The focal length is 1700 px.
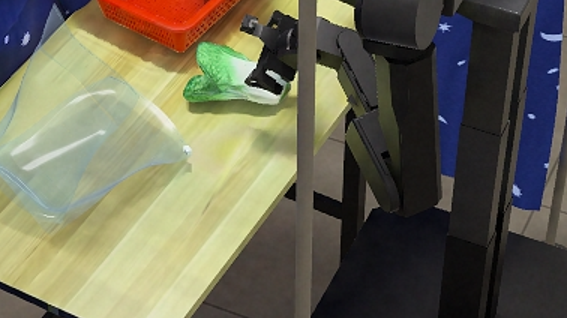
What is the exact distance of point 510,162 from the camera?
310.6 centimetres

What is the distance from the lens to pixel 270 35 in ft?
9.879

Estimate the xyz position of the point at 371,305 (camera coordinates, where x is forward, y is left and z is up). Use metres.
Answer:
(3.496, -0.180, -0.301)

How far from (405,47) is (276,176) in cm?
49.4

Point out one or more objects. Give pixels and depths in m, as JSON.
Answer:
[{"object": "clear plastic bag", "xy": [41, 173], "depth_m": 2.921}]

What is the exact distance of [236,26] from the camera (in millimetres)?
3353

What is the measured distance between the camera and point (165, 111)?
318.2 cm

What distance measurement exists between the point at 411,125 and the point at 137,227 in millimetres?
545

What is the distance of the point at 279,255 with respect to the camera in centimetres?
392.0

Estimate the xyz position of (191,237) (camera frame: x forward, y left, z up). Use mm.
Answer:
(2960, 161, -137)

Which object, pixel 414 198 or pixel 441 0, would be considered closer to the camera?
pixel 441 0

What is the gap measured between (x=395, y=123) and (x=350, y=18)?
65.8cm

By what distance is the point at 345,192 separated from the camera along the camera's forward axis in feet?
12.183

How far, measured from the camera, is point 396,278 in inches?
139.67

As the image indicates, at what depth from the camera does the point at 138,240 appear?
2955 millimetres

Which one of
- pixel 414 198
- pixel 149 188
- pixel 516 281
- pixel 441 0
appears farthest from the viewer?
pixel 516 281

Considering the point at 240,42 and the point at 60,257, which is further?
the point at 240,42

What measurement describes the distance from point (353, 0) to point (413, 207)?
19.13 inches
